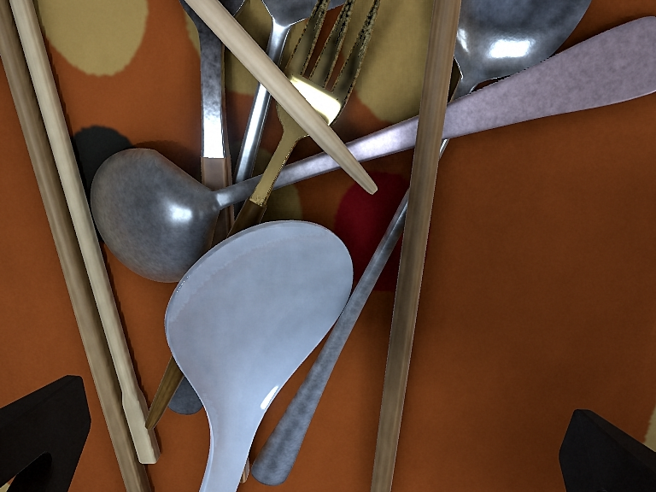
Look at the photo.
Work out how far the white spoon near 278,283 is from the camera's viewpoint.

Approximately 15.5 cm.

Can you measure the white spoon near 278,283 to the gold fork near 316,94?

Approximately 5.5 cm.

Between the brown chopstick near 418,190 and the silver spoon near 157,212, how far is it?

Approximately 7.0 cm.

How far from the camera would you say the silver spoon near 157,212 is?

Approximately 14.1 cm.

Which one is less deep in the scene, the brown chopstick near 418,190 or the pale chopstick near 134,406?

The brown chopstick.

